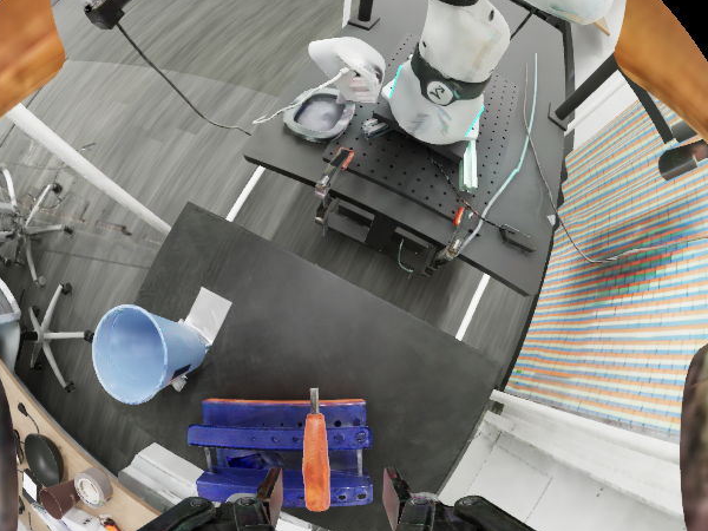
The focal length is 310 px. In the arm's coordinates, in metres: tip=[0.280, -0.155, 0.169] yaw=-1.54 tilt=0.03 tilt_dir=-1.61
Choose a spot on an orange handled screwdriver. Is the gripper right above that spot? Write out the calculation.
Orange handled screwdriver: at (318, 445)
Spot straight below the gripper: (327, 404)
Offset right in the picture ≈ -0.009 m
Offset up in the picture ≈ 0.004 m
Picture right, in the arm's axes = (cos(yaw), sin(yaw)) = (cos(-1.54), sin(-1.54)) = (0.031, -1.000)
Picture up, in the arm's axes = (-sin(yaw), cos(yaw)) = (1.000, 0.031)
Move = offset right · picture right + offset up · picture up = -0.009 · (0.031, -1.000) + 0.004 · (1.000, 0.031) = (0.004, 0.009) m
Target = tip + move = (0.280, -0.155) + (0.004, 0.009) = (0.284, -0.146) m
Length of the move = √(0.004² + 0.009²) = 0.010 m
Lined up (within 0.02 m)? 0.010 < 0.02, so yes
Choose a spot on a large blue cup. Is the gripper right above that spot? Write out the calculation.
Large blue cup: at (164, 346)
Spot straight below the gripper: (327, 404)
Offset right in the picture ≈ -0.140 m
Offset up in the picture ≈ 0.066 m
Picture right, in the arm's axes = (cos(yaw), sin(yaw)) = (cos(-1.54), sin(-1.54)) = (0.031, -1.000)
Picture up, in the arm's axes = (-sin(yaw), cos(yaw)) = (1.000, 0.031)
Move = offset right · picture right + offset up · picture up = -0.140 · (0.031, -1.000) + 0.066 · (1.000, 0.031) = (0.062, 0.142) m
Target = tip + move = (0.280, -0.155) + (0.062, 0.142) = (0.342, -0.013) m
Length of the move = √(0.062² + 0.142²) = 0.155 m
Lined up (within 0.02 m)? 0.155 ≥ 0.02, so no
